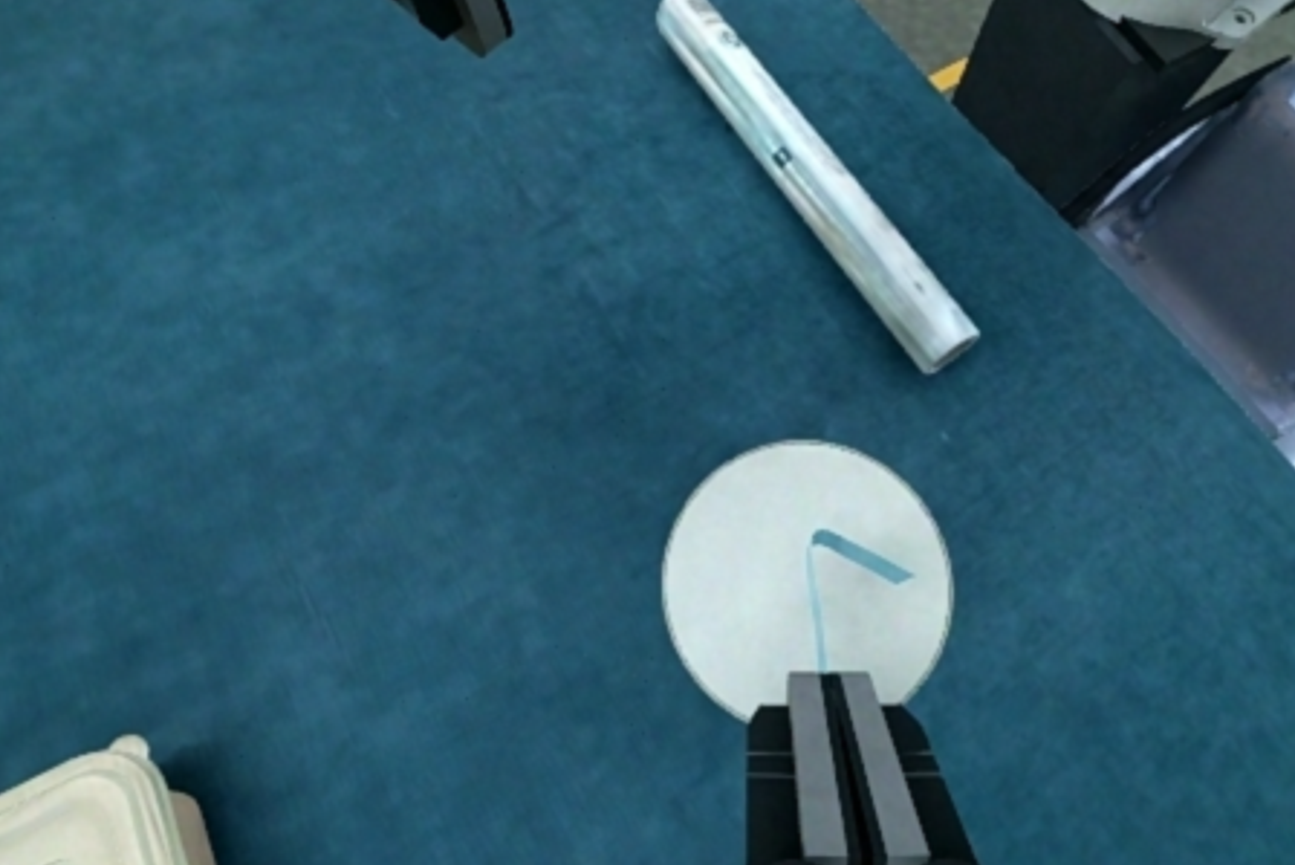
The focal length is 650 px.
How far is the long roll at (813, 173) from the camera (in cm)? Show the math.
Physical span ~ 3.7 cm
Edges: (786, 196), (835, 156)
Apparent span = sqrt((835 - 786)**2 + (196 - 156)**2) = 63 px
Depth = focal length * physical span / apparent span = 650 * 3.7 / 63 = 38.2 cm
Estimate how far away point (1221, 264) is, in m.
0.526
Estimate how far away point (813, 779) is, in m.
0.088
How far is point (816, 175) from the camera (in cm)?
39.0
